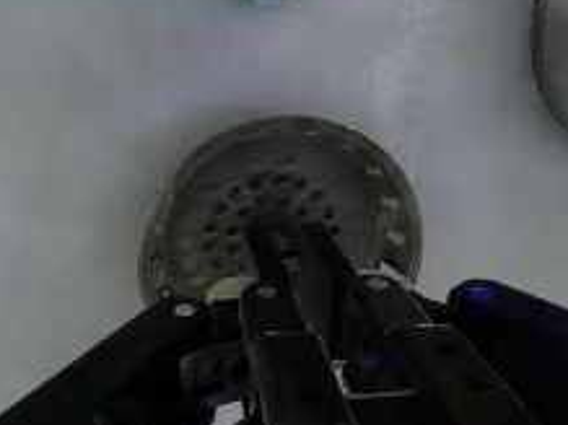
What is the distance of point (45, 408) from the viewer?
8.6 cm

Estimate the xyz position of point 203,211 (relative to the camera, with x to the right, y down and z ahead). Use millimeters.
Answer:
(-27, 0, 176)

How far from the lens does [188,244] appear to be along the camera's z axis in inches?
7.04

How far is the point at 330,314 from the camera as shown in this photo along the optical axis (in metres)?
0.139

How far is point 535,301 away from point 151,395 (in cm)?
8.0

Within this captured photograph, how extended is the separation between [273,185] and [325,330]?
0.053m

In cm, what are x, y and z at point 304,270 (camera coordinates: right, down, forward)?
(0.3, 1.6, 16.2)

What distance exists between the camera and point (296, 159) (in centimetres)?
17.8

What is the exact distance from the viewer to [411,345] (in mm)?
101

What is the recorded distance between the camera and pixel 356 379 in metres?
0.134

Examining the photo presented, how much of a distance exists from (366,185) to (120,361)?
108mm

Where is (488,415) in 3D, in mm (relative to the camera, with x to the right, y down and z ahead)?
(27, 28, 86)

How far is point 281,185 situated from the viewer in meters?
0.180

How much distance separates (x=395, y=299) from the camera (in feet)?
0.405

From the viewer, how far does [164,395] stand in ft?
0.386
